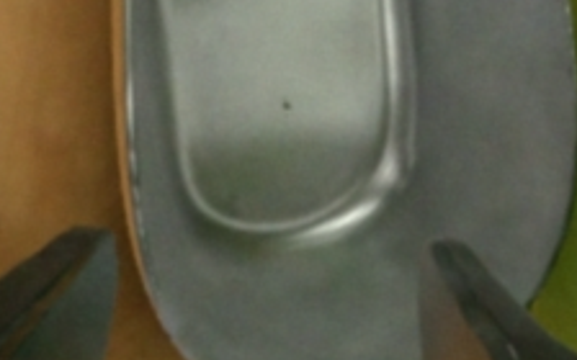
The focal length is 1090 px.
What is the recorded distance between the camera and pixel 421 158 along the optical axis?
0.215 m

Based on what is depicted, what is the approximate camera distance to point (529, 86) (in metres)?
0.194

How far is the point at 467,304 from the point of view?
111 millimetres

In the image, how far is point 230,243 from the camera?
0.681 ft

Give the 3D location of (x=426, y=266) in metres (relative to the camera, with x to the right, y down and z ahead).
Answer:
(0.017, 0.011, 0.138)

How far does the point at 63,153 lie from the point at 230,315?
4.2 cm

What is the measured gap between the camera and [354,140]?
0.696ft

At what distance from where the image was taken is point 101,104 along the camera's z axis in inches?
7.52

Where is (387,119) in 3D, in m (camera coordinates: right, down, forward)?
(0.020, -0.012, 0.214)

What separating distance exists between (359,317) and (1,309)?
10.5cm

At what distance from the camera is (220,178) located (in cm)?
20.3

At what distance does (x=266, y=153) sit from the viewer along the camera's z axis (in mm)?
205

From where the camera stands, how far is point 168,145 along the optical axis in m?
0.195

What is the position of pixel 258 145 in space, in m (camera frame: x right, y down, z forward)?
(-0.006, -0.007, 0.204)
